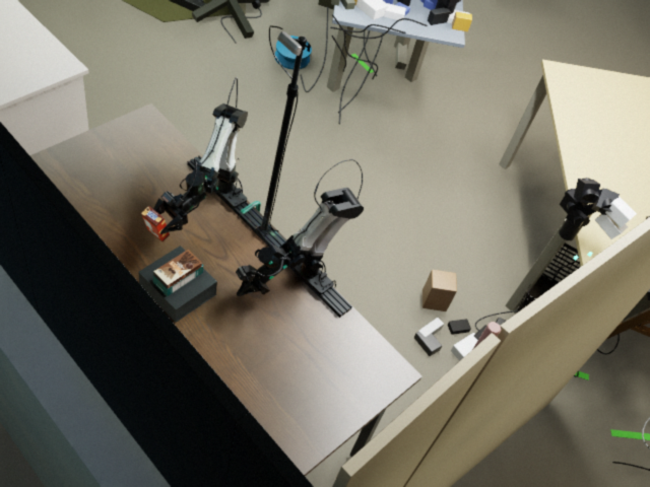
From the lens, the teal cookie box at pixel (190, 276) is about 2.60 metres away.
The camera sees point (214, 403) at a depth of 1.32 metres.
From the camera's viewpoint, the farther of point (82, 253) and the red biscuit box at pixel (153, 227) is the red biscuit box at pixel (153, 227).
Comparing how far point (66, 335) and point (28, 185) are from the camera, the farther is point (66, 335).
